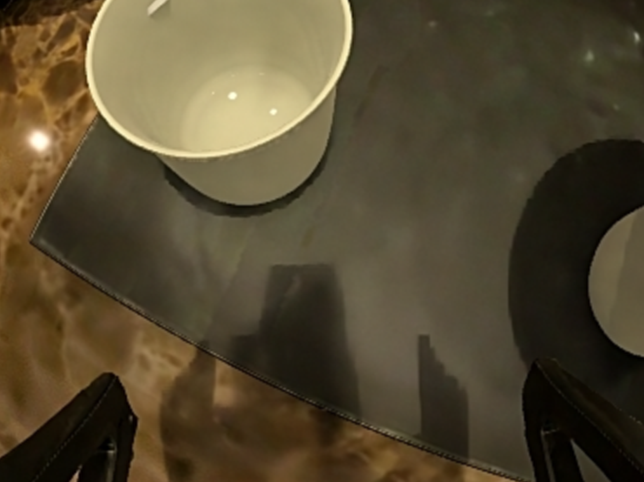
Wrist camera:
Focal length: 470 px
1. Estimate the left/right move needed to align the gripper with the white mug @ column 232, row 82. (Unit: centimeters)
In the left-right direction, the white mug @ column 232, row 82 is displaced from the claw by 4.2 cm to the left.
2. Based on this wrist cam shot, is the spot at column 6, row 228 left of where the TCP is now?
yes
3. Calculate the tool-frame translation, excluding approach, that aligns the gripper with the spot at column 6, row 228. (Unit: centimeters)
Aligning the claw with the spot at column 6, row 228 in the gripper frame takes 17.8 cm to the left and 4.2 cm down.
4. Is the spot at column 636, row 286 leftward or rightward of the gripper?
The side of the gripper that the spot at column 636, row 286 is on is the right.
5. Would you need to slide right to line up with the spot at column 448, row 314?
yes
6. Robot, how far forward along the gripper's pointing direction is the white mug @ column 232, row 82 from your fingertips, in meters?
The gripper's remaining advance to be level with the white mug @ column 232, row 82 is 0.169 m.
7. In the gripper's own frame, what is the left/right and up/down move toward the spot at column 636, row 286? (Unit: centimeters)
To center the spot at column 636, row 286 on the tool axis, the gripper moves 13.1 cm to the right and 2.8 cm down.
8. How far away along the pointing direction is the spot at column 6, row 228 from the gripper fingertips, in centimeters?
Measured along the approach axis, the fingertips are short of the spot at column 6, row 228 by 13.1 cm.
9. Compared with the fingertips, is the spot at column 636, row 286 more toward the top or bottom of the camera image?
The spot at column 636, row 286 is nearer the top of the camera image than the fingertips.
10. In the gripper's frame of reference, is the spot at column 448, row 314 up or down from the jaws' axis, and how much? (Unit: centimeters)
The up/down move of the end effector in its own frame that lines it up with the spot at column 448, row 314 is 6.7 cm down.
